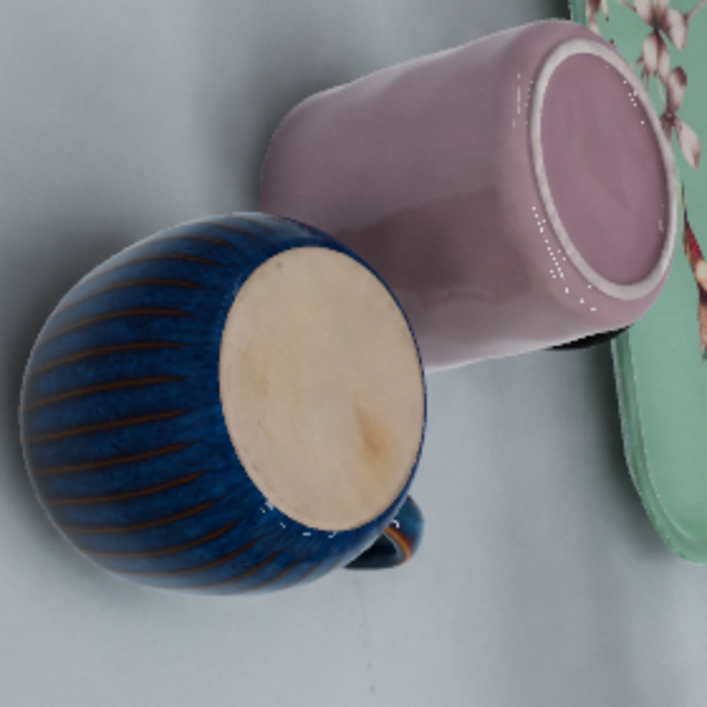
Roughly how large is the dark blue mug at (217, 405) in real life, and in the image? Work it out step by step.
True size: about 9.1 cm
Opposite edges: (20, 405), (426, 405)
Apparent size = 426 - 20 = 406 px
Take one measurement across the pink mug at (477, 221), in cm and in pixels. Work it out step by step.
True size: about 8.4 cm
Opposite edges: (424, 55), (520, 353)
Apparent size = sqrt((520 - 424)^2 + (353 - 55)^2) = 313 px
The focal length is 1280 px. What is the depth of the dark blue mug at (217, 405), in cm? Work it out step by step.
Distance = focal length * true size / apparent size = 1280 * 9.1 / 406 = 28.7 cm
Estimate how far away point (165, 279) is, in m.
0.264
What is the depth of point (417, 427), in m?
0.297
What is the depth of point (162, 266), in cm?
26.7
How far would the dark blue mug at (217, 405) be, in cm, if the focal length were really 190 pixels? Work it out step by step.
Distance = focal length * true size / apparent size = 190 * 9.1 / 406 = 4.3 cm
